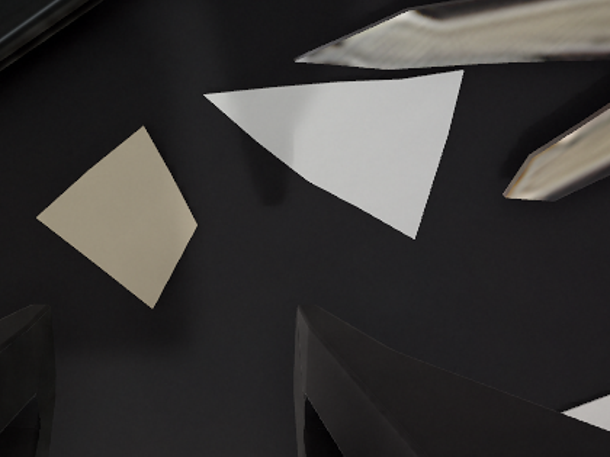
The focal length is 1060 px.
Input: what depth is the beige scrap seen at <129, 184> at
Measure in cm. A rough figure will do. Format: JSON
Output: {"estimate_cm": 16}
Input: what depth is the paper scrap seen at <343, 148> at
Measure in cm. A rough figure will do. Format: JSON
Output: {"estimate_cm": 16}
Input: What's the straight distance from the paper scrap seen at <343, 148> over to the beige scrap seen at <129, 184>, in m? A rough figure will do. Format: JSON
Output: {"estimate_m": 0.03}
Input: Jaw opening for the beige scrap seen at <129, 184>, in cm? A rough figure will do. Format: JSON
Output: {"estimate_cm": 2}
